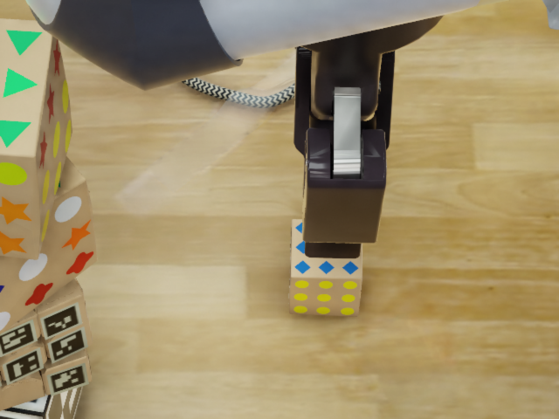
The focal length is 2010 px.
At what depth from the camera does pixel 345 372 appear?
83.9 cm

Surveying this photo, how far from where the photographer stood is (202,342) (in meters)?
0.847

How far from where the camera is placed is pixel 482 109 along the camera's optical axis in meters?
0.923

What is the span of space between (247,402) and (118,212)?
0.368 feet

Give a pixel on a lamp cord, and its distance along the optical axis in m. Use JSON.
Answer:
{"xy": [216, 89], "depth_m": 0.919}

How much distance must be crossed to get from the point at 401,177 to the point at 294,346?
0.101m

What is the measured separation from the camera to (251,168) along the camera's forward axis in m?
0.901

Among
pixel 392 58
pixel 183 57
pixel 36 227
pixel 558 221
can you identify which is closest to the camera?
pixel 183 57

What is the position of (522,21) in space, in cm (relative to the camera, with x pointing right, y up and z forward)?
(11.6, 8.9, 95.5)

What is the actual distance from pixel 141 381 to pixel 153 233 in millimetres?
75

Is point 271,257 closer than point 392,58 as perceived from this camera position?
No

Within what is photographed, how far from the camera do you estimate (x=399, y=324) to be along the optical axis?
0.854 metres

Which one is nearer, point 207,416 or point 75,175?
point 75,175

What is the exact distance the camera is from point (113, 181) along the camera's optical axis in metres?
0.895

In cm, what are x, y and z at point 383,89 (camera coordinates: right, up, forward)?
(3.7, 4.3, 71.5)

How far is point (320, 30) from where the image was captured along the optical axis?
1.658 feet

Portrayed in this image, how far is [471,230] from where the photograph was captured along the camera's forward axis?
883 mm

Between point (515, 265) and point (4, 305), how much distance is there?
0.262 meters
